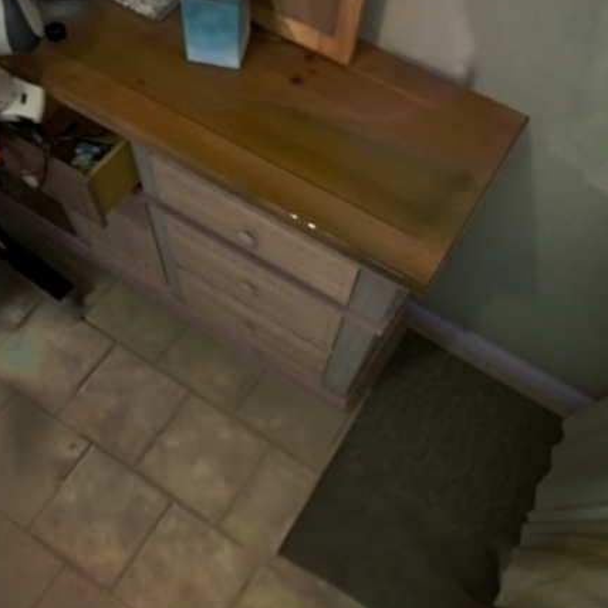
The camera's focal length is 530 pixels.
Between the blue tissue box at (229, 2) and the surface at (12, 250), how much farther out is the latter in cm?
70.1
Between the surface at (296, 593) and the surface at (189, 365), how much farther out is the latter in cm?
29.6
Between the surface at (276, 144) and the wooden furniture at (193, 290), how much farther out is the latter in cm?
52.5
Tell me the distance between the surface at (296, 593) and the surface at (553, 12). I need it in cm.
150.1
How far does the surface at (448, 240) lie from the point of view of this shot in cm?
98.3
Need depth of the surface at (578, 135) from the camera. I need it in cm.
113.0
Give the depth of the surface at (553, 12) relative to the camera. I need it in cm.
99.1
